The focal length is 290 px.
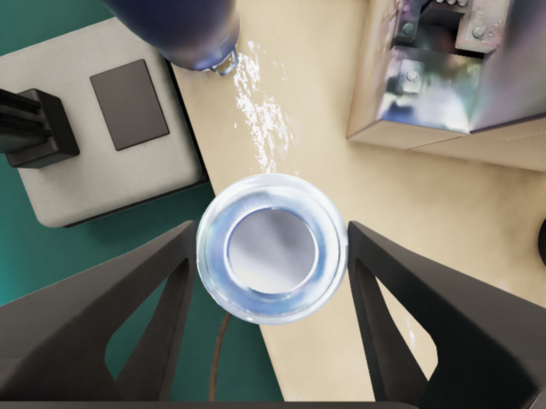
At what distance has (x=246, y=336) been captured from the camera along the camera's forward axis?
40.52 inches

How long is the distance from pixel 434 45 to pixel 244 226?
5.84 inches

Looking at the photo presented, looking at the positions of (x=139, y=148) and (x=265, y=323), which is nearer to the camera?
(x=265, y=323)

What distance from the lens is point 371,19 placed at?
21.6 centimetres

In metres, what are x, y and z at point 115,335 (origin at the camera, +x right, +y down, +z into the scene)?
(-0.553, 0.460, 1.031)

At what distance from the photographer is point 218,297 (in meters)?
0.113

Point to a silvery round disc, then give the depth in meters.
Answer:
(262,236), 0.111 meters

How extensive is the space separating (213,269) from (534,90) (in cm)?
14.8

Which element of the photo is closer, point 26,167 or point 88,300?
point 88,300

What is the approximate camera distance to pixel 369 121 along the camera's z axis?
18.0 cm

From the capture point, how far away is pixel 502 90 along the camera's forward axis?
0.138 meters

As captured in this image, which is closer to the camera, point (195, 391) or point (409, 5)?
point (409, 5)

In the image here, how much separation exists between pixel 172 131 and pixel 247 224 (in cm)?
73.7

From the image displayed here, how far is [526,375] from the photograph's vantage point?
0.121ft

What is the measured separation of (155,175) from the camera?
780 mm

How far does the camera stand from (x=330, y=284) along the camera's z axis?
112 mm

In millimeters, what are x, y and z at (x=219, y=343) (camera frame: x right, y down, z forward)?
(-67, 173, 366)

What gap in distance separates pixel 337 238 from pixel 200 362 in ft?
3.649
